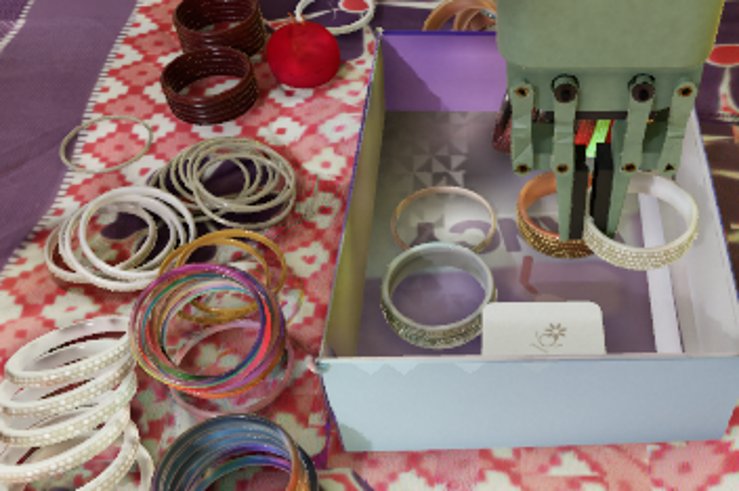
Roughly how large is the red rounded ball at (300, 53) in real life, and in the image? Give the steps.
Real size: about 5.2 cm
Opposite edges: (268, 42), (337, 67)
Apparent size = sqrt((337 - 268)^2 + (67 - 42)^2) = 73 px
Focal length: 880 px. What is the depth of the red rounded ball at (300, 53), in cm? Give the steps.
Distance = focal length * real size / apparent size = 880 * 5.2 / 73 = 62.7 cm
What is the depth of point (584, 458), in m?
0.46
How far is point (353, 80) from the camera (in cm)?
66.6
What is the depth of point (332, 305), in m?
0.43
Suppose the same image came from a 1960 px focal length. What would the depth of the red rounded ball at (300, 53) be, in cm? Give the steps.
Distance = focal length * real size / apparent size = 1960 * 5.2 / 73 = 139.6 cm
